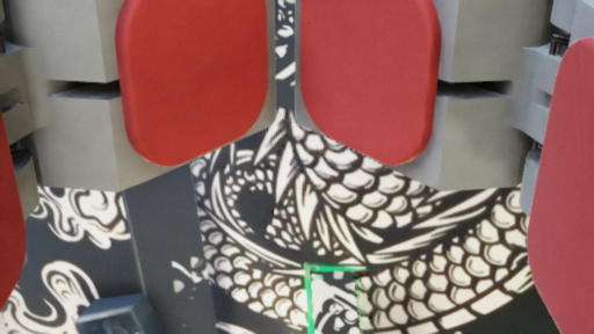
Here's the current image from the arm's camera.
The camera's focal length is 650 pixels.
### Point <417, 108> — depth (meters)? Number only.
0.10

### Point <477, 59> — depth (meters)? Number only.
0.10

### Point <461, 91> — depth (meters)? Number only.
0.10

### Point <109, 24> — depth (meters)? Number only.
0.09

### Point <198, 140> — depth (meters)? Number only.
0.11

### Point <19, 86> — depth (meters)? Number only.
0.09

